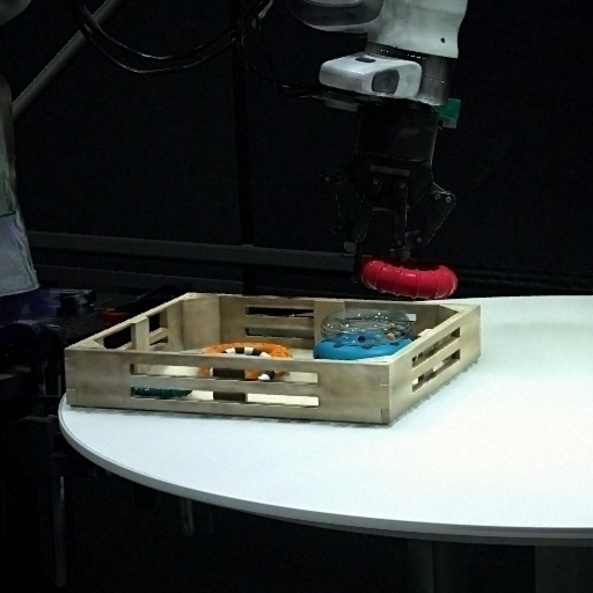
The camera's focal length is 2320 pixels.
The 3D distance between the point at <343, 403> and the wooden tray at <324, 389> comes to 0.02 meters.
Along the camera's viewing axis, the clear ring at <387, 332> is 2.12 meters out.
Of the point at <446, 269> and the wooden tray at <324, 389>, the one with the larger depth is the point at <446, 269>.
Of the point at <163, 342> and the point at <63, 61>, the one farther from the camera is the point at <63, 61>.
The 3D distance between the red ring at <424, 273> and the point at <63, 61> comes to 0.98 meters.
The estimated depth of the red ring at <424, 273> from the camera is 2.23 meters.
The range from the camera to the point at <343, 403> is 1.95 meters.
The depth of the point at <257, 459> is 1.85 meters.
